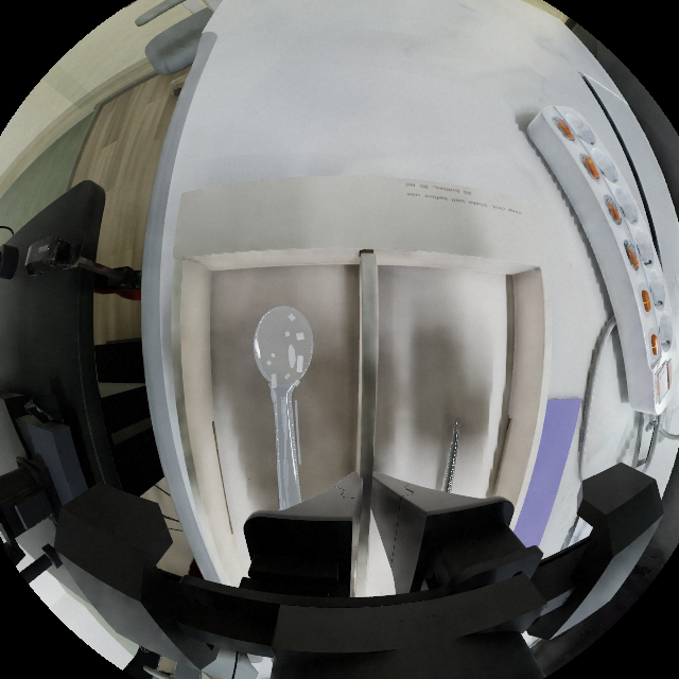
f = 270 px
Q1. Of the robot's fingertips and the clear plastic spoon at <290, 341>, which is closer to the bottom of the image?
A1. The robot's fingertips are closer to the bottom edge than the clear plastic spoon at <290, 341>.

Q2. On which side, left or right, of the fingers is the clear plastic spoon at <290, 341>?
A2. From what I can see, left.

